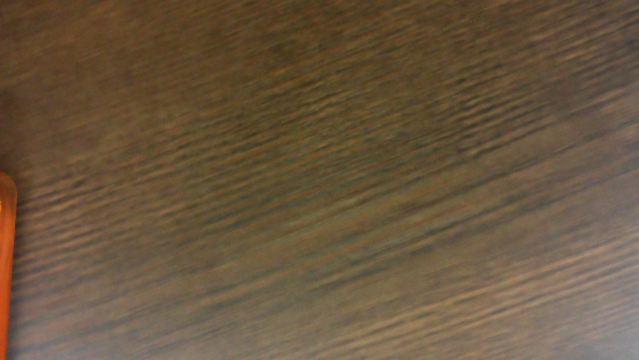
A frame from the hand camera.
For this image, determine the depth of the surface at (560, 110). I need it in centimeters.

About 19.8 centimeters.

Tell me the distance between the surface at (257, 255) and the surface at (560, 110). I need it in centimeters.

About 8.8 centimeters.

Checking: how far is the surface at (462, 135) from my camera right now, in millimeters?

About 198 millimeters.

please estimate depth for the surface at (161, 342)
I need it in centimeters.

About 20.7 centimeters.

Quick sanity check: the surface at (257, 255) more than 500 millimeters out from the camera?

No.

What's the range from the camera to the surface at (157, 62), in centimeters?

About 19.4 centimeters.

